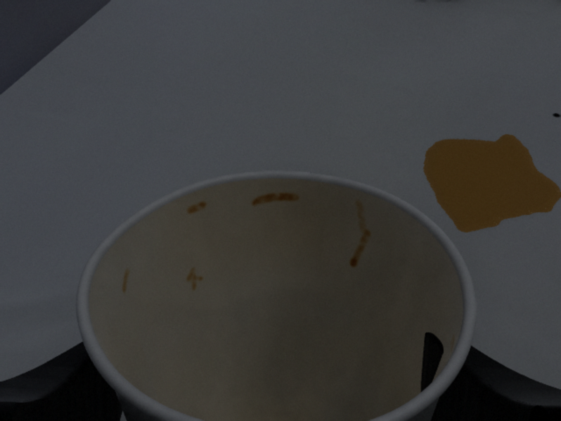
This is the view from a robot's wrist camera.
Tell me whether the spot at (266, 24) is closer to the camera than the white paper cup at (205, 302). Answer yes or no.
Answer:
No
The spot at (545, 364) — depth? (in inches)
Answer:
Approximately 10.6 in
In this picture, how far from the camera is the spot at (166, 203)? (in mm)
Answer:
Approximately 171 mm
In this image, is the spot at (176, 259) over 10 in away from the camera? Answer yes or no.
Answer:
No
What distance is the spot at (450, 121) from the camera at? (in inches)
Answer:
Approximately 15.4 in
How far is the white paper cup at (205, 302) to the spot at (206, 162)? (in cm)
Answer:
Approximately 18.7 cm
